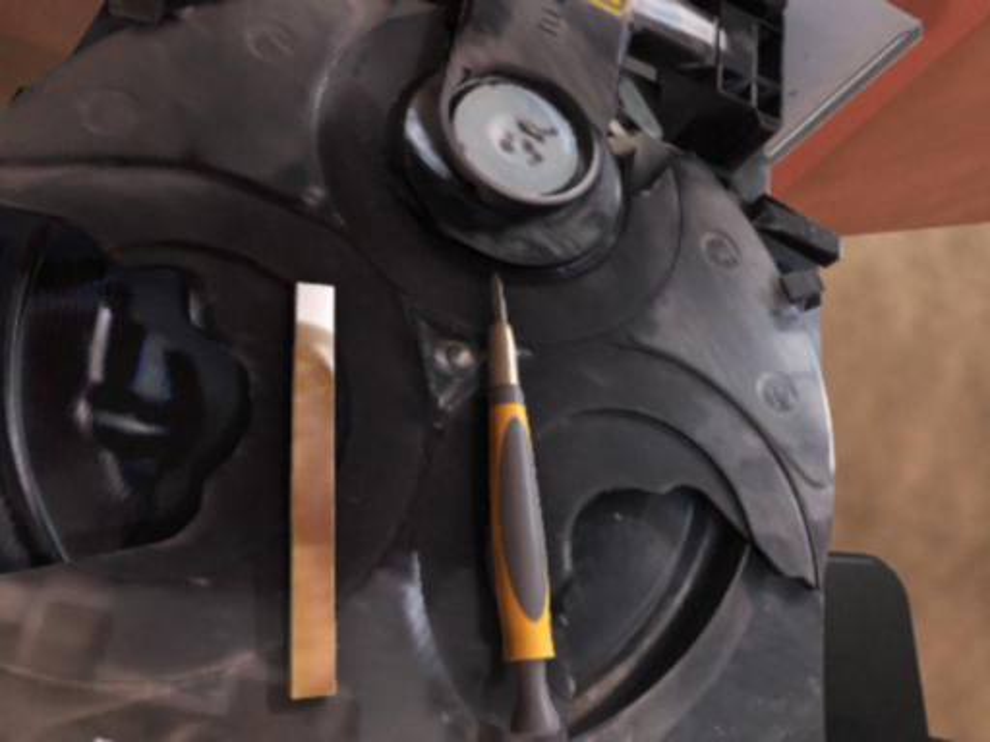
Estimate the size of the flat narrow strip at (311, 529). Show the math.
Real size: about 9.5 cm
Endpoints: (311, 284), (311, 697)
Size in pixels = 697 - 284 = 413 px
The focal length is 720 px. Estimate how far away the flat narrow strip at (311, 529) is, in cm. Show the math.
Distance = focal length * real size / size in pixels = 720 * 9.5 / 413 = 16.6 cm
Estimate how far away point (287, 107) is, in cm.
20.3
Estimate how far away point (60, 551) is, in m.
0.15
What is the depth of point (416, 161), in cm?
20.7
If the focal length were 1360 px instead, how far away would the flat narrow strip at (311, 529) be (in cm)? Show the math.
Distance = focal length * real size / size in pixels = 1360 * 9.5 / 413 = 31.3 cm
